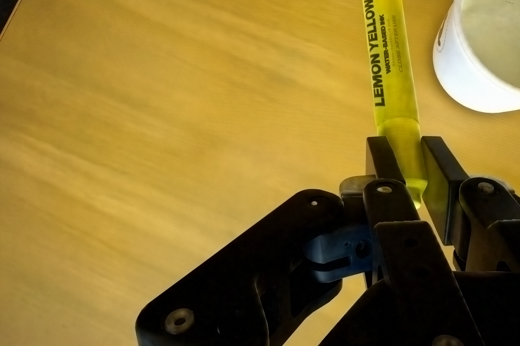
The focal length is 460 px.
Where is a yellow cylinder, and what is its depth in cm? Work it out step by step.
Pixel: (386, 37)
Edge pixels: (367, 44), (407, 39)
Apparent span = sqrt((407 - 367)**2 + (44 - 39)**2) = 40 px
True span ~ 1.7 cm
Depth = focal length * true span / apparent span = 460 * 1.7 / 40 = 19.6 cm
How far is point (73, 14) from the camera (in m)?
0.34
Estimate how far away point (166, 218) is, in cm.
31.6
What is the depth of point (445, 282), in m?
0.08
